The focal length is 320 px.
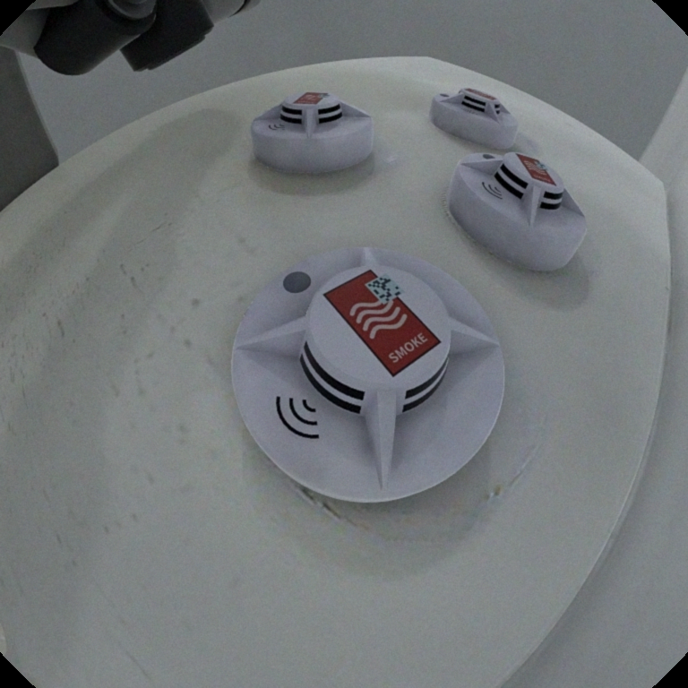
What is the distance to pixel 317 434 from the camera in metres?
0.086

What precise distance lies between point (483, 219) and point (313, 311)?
123mm

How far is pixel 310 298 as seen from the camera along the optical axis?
0.360 feet

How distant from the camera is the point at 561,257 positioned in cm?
15.2

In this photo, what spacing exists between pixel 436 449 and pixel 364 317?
4.3 centimetres

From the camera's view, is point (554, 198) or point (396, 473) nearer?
point (396, 473)

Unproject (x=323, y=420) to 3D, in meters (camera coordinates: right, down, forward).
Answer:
(-0.006, 0.022, 0.089)

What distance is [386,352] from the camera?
0.083 meters

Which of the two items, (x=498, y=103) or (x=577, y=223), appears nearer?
(x=577, y=223)

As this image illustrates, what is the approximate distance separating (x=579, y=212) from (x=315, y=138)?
179mm

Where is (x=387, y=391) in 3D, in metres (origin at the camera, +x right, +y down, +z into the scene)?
(0.011, 0.012, 0.080)

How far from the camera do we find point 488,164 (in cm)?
15.9

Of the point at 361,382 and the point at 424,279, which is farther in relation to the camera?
the point at 424,279

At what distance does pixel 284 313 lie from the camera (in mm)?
107

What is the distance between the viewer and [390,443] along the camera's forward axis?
8.0 centimetres

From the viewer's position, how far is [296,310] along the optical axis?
107 millimetres

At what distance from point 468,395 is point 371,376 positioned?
0.036m
